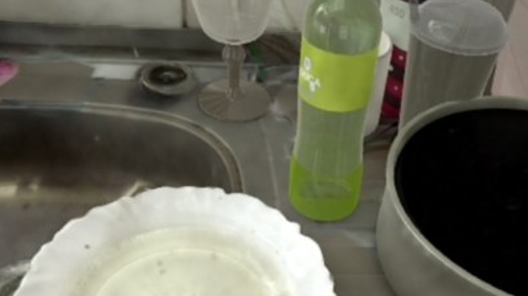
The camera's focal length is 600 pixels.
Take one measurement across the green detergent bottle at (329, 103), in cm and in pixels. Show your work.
Real size ≈ 5.7 cm
Endpoints: (297, 99), (369, 108)
Apparent size = √((369 − 297)² + (108 − 99)²) = 73 px
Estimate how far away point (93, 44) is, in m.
0.681
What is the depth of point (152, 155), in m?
0.664
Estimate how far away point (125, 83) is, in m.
0.673
